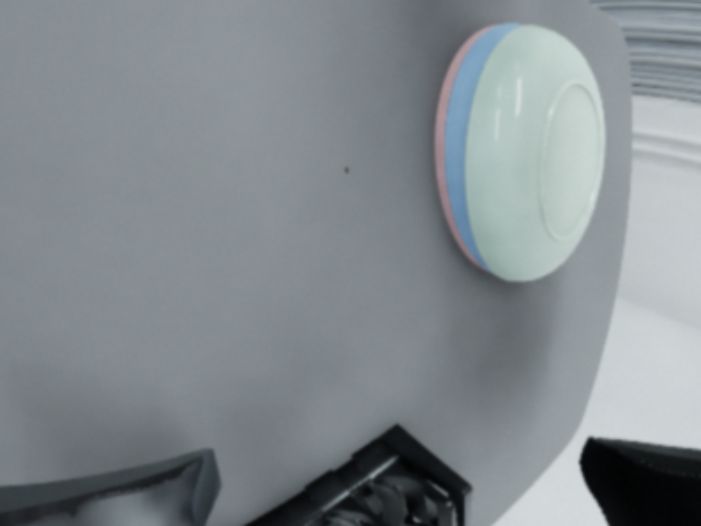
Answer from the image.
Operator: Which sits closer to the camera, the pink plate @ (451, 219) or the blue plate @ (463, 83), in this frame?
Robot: blue plate
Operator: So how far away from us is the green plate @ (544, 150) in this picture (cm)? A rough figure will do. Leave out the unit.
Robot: 19
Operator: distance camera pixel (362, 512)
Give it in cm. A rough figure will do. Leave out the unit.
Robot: 20
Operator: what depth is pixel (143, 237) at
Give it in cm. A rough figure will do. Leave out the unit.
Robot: 14
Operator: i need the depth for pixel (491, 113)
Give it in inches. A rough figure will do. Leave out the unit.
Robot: 7
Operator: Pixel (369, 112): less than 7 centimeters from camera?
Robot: no
